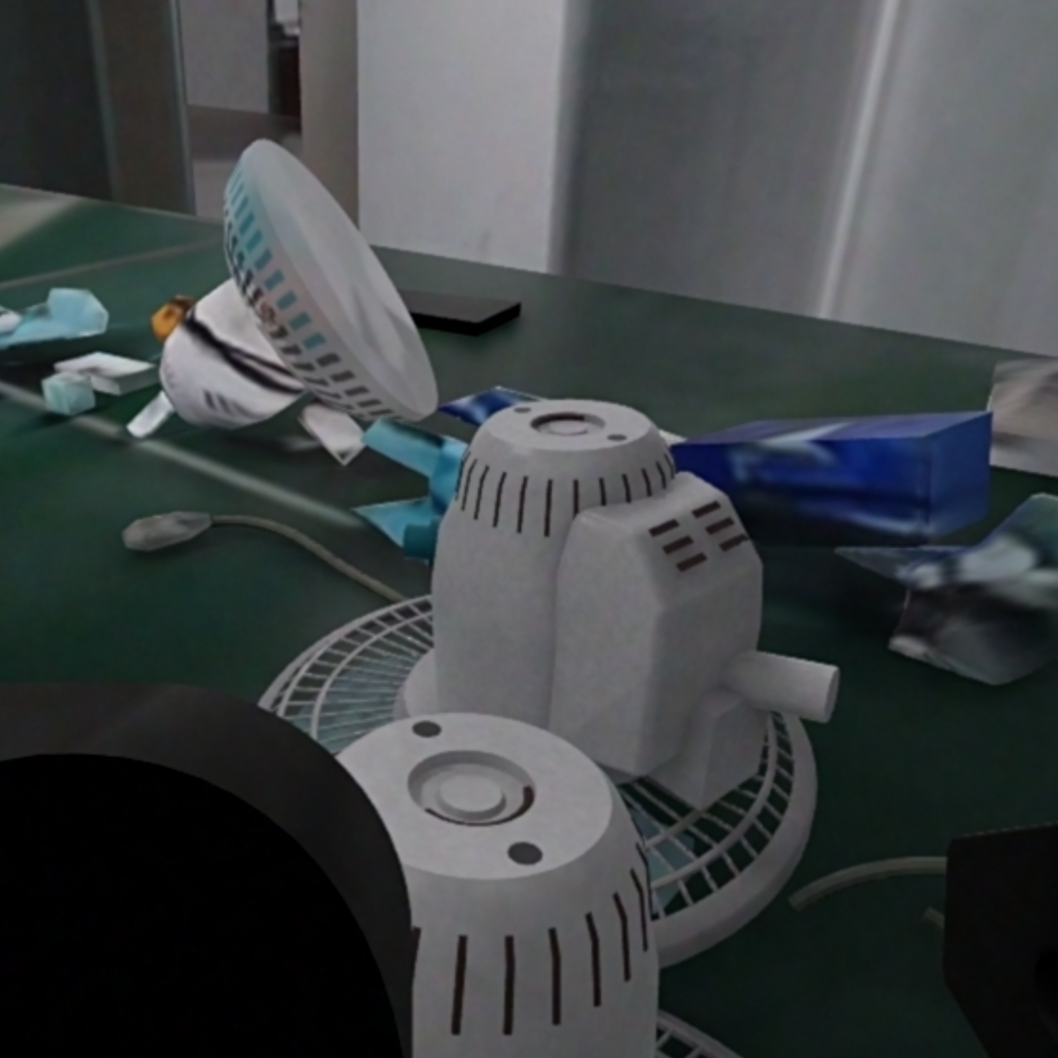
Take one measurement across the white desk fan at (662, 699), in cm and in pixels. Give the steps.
Physical size ≈ 17.6 cm
Edge pixels: (403, 529), (815, 799)
Size in the image = √((815 - 403)² + (799 - 529)²) = 493 px
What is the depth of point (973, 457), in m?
0.595
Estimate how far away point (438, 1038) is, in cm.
18.0
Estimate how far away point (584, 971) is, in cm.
18.3
